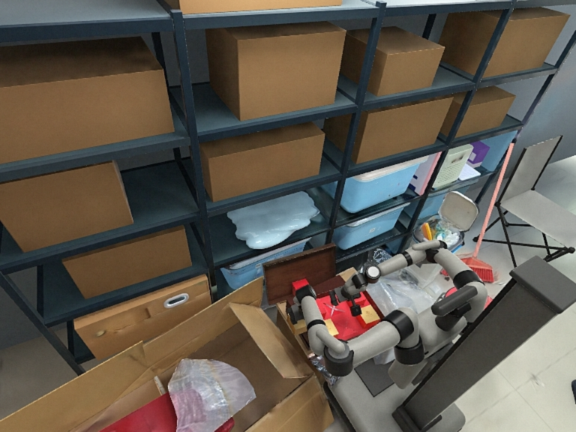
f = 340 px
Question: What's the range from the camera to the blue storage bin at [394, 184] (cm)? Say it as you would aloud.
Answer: One hundred seventy-eight centimetres.

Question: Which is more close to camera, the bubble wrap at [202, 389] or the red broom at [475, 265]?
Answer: The bubble wrap.

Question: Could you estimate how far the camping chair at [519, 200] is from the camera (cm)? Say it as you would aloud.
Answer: Two hundred forty-five centimetres.

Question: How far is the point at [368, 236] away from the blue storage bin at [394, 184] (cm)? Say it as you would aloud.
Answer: Thirty-nine centimetres.

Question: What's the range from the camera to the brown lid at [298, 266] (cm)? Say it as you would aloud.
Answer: One hundred seventy-eight centimetres.

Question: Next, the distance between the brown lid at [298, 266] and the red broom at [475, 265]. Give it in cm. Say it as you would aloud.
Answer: One hundred thirty-three centimetres.

